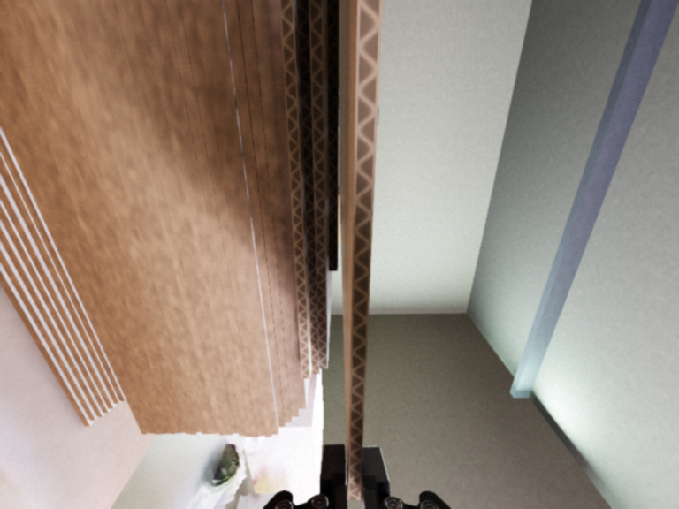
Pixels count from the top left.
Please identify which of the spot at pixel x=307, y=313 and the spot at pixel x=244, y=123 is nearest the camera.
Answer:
the spot at pixel x=244, y=123
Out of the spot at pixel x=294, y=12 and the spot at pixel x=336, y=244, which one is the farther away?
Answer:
the spot at pixel x=336, y=244
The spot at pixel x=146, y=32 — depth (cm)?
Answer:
roughly 9.5 cm
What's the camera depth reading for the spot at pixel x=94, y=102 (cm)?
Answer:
roughly 10.8 cm
